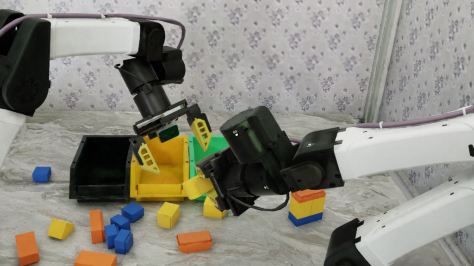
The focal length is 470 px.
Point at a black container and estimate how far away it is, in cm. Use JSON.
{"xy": [101, 176], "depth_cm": 108.2}
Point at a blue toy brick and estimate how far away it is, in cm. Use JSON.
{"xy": [134, 208], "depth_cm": 94.6}
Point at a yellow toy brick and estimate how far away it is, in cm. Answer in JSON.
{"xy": [57, 231], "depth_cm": 88.5}
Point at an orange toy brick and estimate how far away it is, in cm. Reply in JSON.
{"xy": [24, 251], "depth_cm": 82.3}
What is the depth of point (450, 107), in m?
1.052
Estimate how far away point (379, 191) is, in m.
1.092
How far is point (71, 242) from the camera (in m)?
0.885
